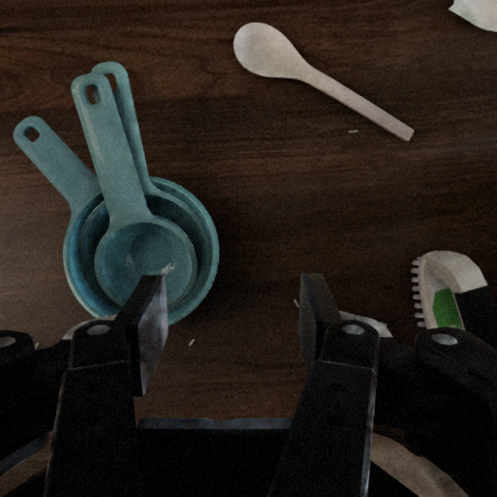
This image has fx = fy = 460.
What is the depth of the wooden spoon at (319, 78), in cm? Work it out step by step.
Actual size ≈ 12.0 cm
Edge pixels: (235, 36), (382, 109)
Size in the image = √((382 − 235)² + (109 − 36)²) = 164 px
Distance = focal length × actual size ÷ size in the image = 460 × 12.0 ÷ 164 = 33.7 cm
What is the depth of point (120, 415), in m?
0.070
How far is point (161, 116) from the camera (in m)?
0.342
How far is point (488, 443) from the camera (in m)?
0.094
